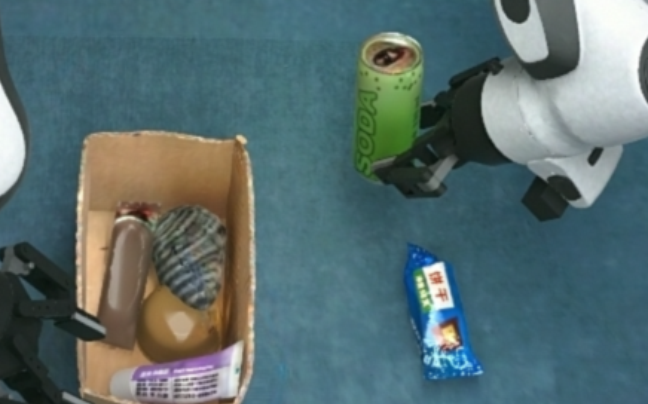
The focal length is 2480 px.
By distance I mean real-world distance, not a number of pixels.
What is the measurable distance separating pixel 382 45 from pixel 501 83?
6.23 inches

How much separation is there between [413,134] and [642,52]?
0.32m

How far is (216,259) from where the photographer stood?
210.2 centimetres

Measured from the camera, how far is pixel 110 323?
2104mm

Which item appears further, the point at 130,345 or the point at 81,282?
the point at 130,345

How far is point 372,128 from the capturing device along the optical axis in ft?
6.74

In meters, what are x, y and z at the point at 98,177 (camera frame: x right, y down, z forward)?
(-0.191, -0.021, 2.106)

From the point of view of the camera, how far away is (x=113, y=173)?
210.0cm

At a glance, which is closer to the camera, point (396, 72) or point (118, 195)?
point (396, 72)

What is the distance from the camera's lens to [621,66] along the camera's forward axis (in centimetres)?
180.1

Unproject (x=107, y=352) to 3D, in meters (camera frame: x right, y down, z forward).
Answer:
(-0.185, 0.129, 2.119)

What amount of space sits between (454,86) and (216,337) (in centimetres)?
29.5

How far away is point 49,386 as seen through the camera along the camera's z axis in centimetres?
183.5

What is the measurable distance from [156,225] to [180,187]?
3.8 cm

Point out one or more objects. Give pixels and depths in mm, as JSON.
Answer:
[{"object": "blue cookie packet", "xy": [422, 275], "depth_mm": 2155}, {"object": "green drink can", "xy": [393, 54], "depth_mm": 2031}]

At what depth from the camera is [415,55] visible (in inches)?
79.95

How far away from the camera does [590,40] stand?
1.82m

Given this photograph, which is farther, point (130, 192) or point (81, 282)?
point (130, 192)
